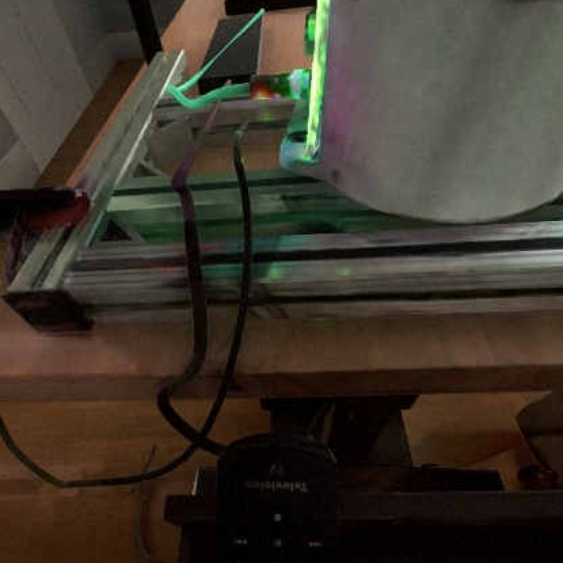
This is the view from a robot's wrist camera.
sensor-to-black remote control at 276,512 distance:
12.6 cm
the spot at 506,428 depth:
83.9 cm
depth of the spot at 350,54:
16.2 cm
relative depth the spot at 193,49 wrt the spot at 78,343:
38.0 cm
